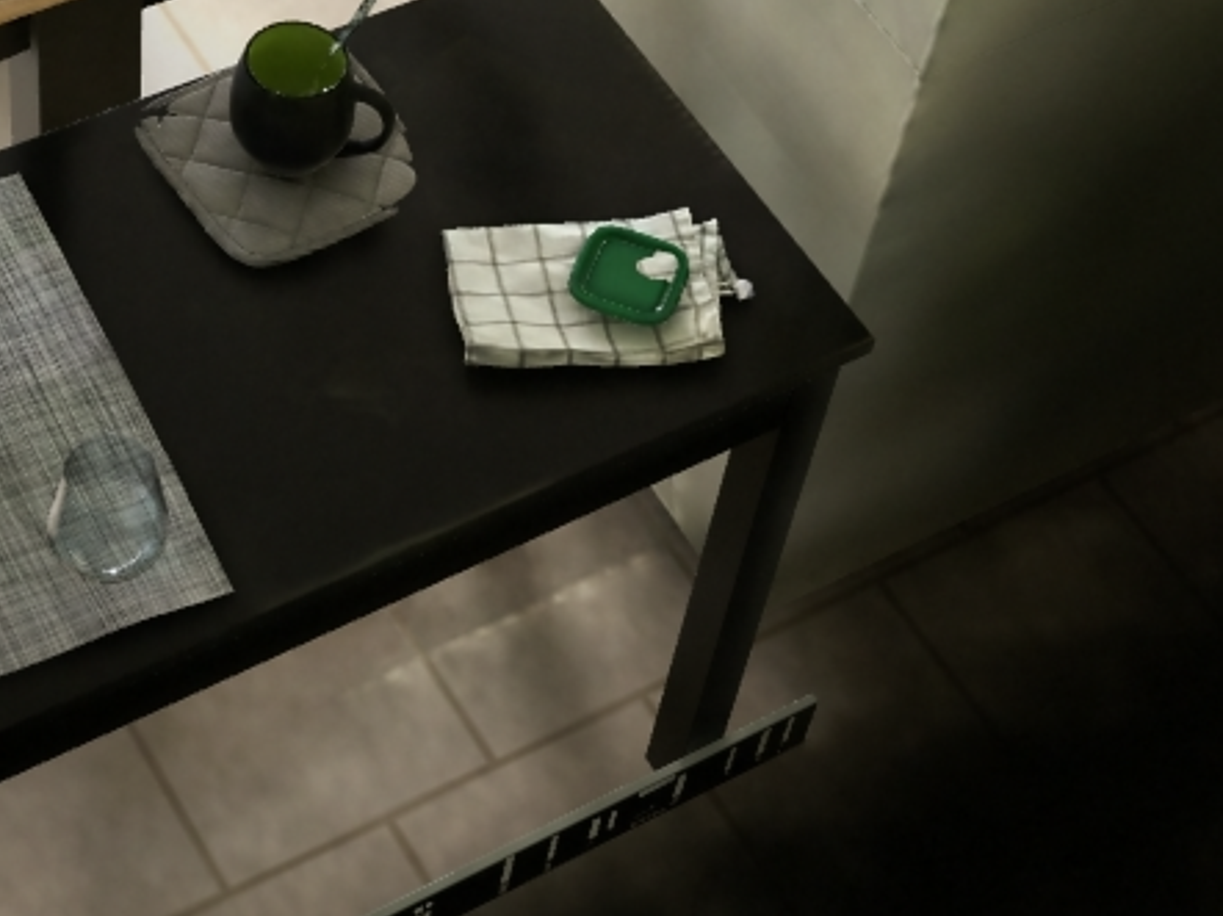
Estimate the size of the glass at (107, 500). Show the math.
Actual size: about 11.0 cm
Endpoints: (107, 435), (107, 583)
Size in pixels = 583 - 435 = 148 px
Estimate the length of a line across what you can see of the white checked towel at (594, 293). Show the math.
Actual size: about 25.2 cm
Endpoints: (454, 306), (746, 280)
Size in pixels = sqrt((746 - 454)^2 + (306 - 280)^2) = 293 px
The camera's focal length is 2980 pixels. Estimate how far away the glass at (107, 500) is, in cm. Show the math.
Distance from the camera = focal length * actual size / size in pixels = 2980 * 11.0 / 148 = 221.5 cm
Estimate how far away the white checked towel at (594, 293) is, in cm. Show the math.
Distance from the camera = focal length * actual size / size in pixels = 2980 * 25.2 / 293 = 256.3 cm
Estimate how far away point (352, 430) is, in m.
2.356
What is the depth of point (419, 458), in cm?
234.6
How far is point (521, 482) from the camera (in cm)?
234.1
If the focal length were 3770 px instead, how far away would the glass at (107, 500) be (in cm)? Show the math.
Distance from the camera = focal length * actual size / size in pixels = 3770 * 11.0 / 148 = 280.2 cm
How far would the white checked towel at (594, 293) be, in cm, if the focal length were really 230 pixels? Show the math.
Distance from the camera = focal length * actual size / size in pixels = 230 * 25.2 / 293 = 19.8 cm
